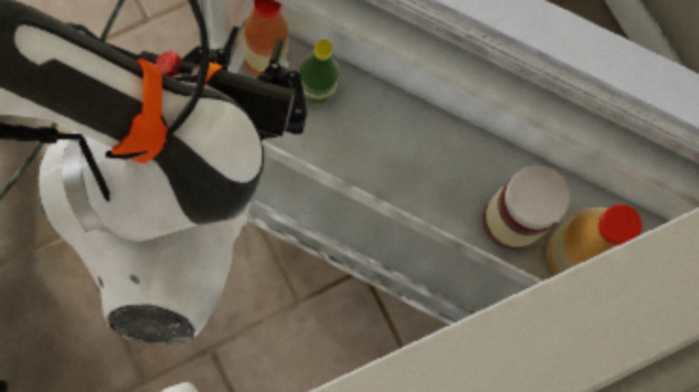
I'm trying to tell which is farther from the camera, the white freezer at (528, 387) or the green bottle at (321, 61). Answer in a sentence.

Between the white freezer at (528, 387) and the green bottle at (321, 61), the one lying at greater depth is the green bottle.

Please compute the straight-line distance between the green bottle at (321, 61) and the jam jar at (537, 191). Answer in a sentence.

Measured in 3D, the distance from the green bottle at (321, 61) to the jam jar at (537, 191) is 26.2 cm.

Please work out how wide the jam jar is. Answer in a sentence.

The width across the jam jar works out to 6.5 cm.

